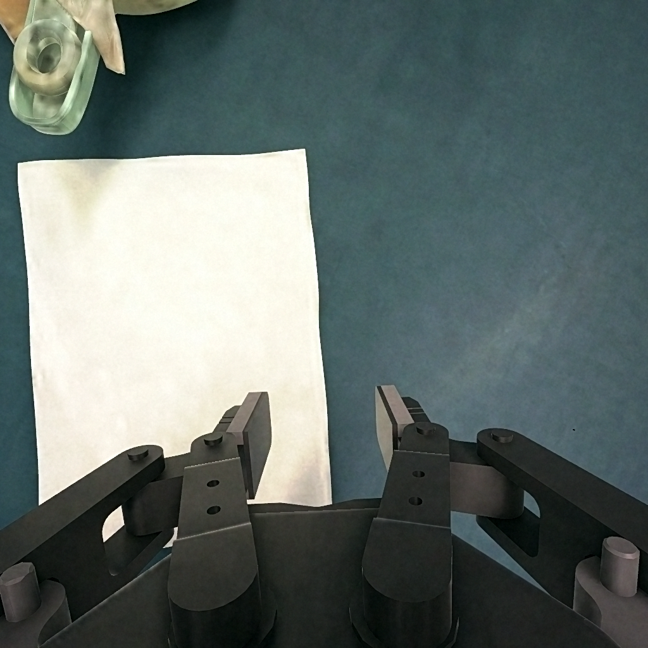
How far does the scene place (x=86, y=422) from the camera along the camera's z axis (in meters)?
0.212

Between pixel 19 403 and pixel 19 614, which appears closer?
pixel 19 614

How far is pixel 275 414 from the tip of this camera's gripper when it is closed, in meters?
0.076

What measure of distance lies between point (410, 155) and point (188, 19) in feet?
0.451

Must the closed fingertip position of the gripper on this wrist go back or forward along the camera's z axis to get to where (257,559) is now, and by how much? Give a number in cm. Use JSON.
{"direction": "back", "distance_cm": 8.2}

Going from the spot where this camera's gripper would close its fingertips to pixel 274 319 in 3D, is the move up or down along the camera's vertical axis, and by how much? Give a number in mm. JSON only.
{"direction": "up", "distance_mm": 38}

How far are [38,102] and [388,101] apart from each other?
166mm

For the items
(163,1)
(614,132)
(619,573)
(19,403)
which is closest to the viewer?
(619,573)

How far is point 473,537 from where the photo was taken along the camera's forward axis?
0.235m

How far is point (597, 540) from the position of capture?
0.241ft

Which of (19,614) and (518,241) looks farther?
(518,241)

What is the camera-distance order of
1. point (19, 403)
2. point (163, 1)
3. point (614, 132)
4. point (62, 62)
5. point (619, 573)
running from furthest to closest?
point (614, 132)
point (19, 403)
point (163, 1)
point (62, 62)
point (619, 573)

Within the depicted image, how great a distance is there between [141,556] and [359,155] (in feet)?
0.673

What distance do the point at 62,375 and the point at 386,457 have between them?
0.573 ft

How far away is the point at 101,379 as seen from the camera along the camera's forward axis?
0.214 meters

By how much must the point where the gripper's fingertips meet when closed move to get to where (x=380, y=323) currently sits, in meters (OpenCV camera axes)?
(0.032, -0.035, 0.075)

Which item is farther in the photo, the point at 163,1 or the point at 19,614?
the point at 163,1

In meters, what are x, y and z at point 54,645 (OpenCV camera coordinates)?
(-0.037, 0.044, 0.056)

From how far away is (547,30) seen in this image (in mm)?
231

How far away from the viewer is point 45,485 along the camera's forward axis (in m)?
0.206

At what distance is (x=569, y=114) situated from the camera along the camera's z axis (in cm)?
23.3

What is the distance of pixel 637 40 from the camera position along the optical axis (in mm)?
235

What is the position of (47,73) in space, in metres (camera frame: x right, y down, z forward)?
(-0.104, -0.094, 0.154)

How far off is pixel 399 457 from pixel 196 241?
171mm

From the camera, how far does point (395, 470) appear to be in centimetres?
8.3

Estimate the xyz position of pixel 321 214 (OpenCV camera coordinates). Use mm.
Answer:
(-1, -60, 224)

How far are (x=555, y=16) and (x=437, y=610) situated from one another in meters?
0.301
